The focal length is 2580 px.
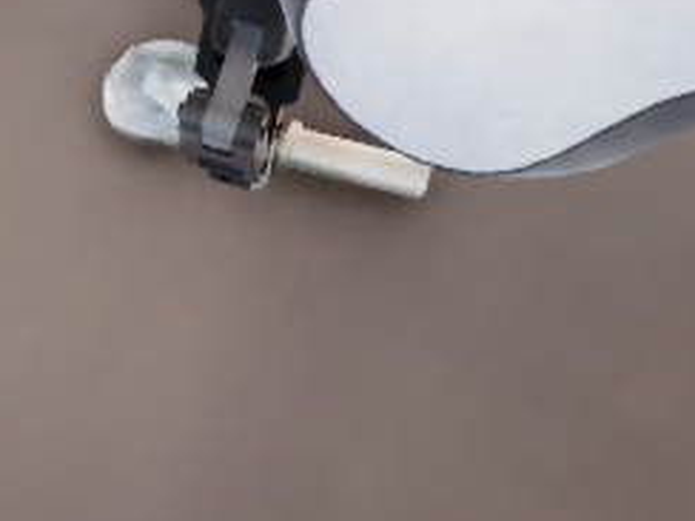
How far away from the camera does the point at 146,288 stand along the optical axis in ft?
2.851

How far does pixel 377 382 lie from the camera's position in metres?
0.855

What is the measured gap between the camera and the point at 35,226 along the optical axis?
880 millimetres

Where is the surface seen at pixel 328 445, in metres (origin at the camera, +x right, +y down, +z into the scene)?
(-0.006, 0.060, 0.842)

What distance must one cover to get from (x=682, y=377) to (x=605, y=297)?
0.126 ft

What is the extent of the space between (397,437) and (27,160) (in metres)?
0.165

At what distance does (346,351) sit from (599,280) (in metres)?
0.092

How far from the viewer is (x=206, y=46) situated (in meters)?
0.802

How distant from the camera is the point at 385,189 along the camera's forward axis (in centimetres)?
88.1

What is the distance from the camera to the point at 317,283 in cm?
87.4

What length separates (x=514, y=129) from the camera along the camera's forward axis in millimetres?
567

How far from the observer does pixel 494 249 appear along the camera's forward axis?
884mm

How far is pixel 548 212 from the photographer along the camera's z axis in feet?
2.931

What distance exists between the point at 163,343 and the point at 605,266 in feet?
0.503

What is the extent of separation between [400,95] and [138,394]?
0.301m

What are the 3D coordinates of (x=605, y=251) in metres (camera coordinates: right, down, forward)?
(0.088, -0.003, 0.886)

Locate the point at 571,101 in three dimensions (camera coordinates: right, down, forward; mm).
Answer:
(48, -34, 556)

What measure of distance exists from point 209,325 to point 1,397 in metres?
0.073
